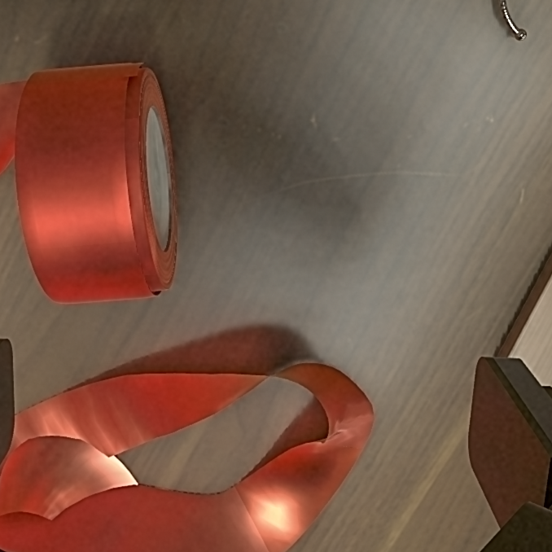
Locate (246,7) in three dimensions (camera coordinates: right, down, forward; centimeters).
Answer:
(-1.2, -10.8, 30.7)

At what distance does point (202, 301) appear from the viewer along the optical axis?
1.134ft

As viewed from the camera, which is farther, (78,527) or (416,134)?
(78,527)

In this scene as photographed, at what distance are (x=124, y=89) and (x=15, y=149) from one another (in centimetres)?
4.0

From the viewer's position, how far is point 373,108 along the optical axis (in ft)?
1.05

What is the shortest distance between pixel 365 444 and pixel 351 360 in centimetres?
4.2

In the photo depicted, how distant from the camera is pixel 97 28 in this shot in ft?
1.01

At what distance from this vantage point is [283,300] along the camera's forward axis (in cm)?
34.6

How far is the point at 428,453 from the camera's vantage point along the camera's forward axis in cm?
37.0

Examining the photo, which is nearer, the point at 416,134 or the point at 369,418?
the point at 416,134

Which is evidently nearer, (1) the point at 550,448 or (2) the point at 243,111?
(1) the point at 550,448

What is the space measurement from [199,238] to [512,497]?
0.23m

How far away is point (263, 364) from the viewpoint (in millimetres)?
355

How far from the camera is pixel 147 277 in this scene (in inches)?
10.48

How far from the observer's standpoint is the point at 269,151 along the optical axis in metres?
0.33

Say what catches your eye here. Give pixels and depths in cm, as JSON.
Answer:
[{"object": "red orange ribbon", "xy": [111, 191], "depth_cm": 24.4}]

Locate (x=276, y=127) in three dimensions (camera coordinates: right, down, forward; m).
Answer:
(0.000, -0.062, 0.322)

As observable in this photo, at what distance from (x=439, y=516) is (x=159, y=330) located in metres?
0.16
